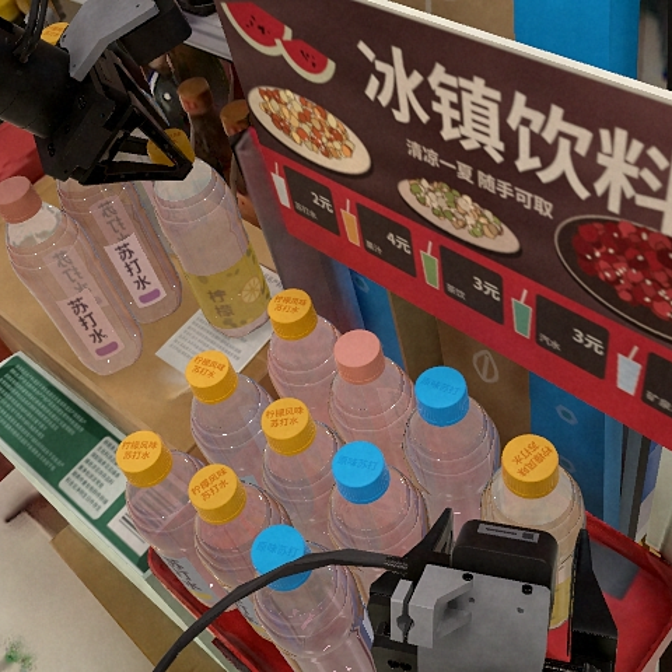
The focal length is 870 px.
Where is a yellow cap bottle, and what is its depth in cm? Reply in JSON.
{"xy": [216, 251], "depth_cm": 66.7}
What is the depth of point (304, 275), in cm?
66.3
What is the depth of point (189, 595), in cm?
68.1
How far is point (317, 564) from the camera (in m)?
0.396
